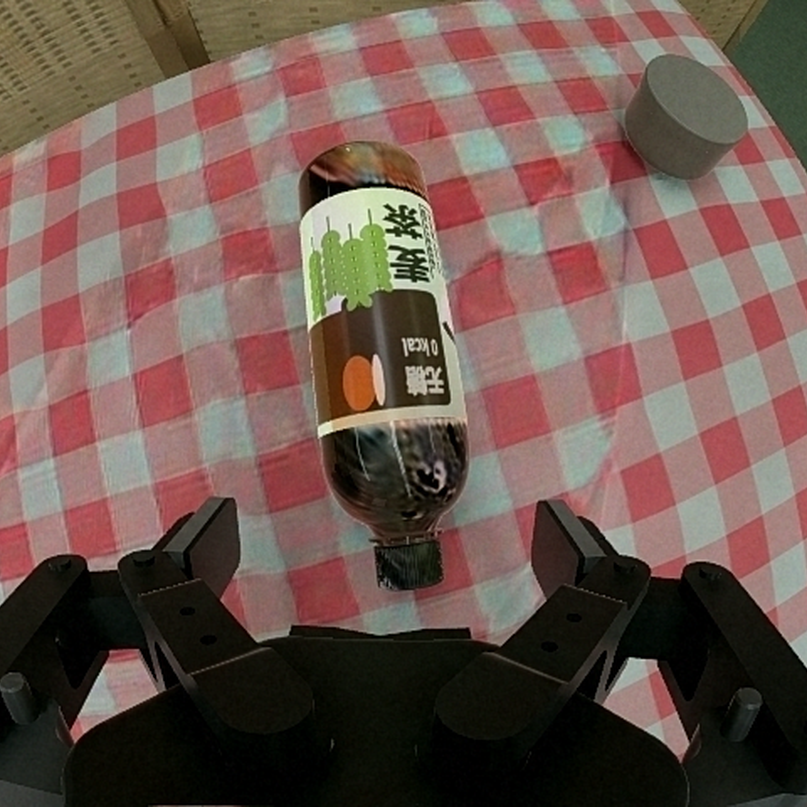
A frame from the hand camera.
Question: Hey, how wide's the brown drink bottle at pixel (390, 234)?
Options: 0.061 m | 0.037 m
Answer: 0.061 m

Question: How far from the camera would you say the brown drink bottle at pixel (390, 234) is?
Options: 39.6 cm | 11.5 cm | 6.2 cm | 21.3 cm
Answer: 21.3 cm

